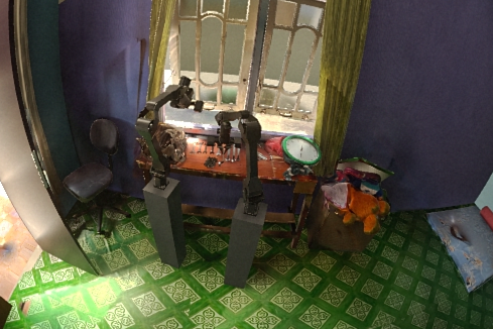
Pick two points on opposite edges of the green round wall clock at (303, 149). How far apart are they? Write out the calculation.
Real span ~ 27.0 cm
Edges: (283, 140), (320, 158)
Span in pixels = sqrt((320 - 283)**2 + (158 - 140)**2) = 41 px
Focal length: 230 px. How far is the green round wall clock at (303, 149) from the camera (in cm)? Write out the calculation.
Depth = focal length * real span / span in pixels = 230 * 27.0 / 41 = 151.5 cm
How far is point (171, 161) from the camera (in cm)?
121.0
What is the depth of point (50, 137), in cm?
130.9
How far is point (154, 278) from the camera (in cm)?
124.2
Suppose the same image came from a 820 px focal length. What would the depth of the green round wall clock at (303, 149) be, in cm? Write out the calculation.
Depth = focal length * real span / span in pixels = 820 * 27.0 / 41 = 540.0 cm
